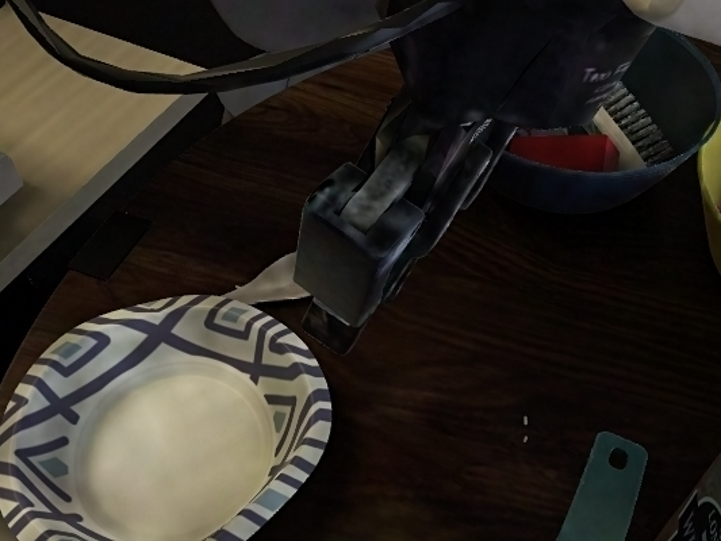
- Has pixel (279, 35) got more than 30 inches of space between it and the camera? Return JSON.
- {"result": true}
- What distance separates pixel (418, 409) from the camera? (Unit: inches) Return JSON.
- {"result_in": 15.8}
- How far into the scene is pixel (272, 268), counting from the camera? (Unit: inches) Return JSON.
- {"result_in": 17.9}
- How far away does pixel (401, 424) sit from the point where this was shot? (Unit: inches) Return JSON.
- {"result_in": 15.6}
- I'd like to know which is nearer the camera: pixel (624, 184) or pixel (252, 75). Return JSON.
- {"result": "pixel (252, 75)"}
